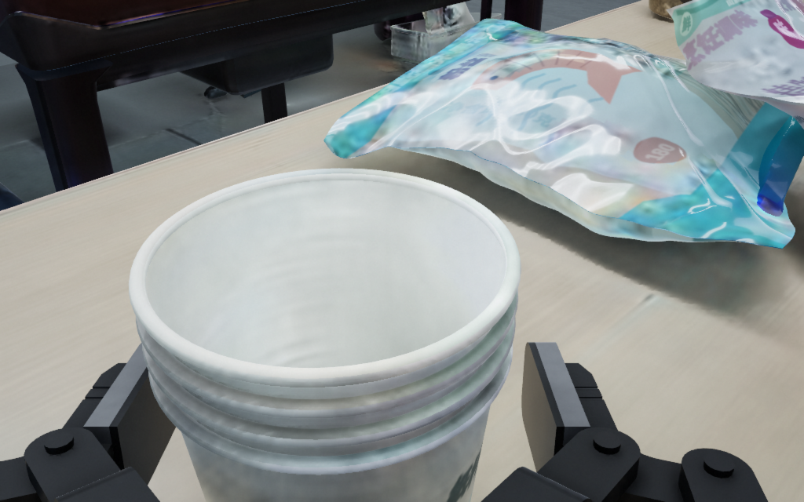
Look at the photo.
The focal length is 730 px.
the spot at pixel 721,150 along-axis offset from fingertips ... 16.7 cm
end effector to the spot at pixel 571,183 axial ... 15.1 cm
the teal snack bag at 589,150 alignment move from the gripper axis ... 9.8 cm to the right; 1.5 cm up
